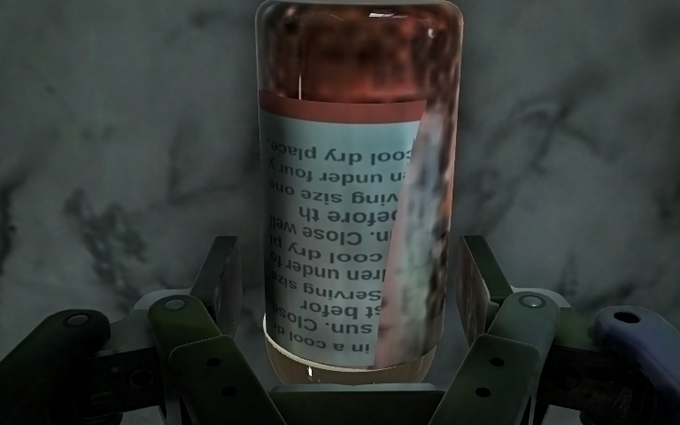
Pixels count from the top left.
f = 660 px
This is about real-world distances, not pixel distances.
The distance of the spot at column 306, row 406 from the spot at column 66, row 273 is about 0.127 m.
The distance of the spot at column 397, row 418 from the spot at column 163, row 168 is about 0.117 m.
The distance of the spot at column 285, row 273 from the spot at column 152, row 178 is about 0.062 m.
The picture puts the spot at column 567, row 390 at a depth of 0.138 m.
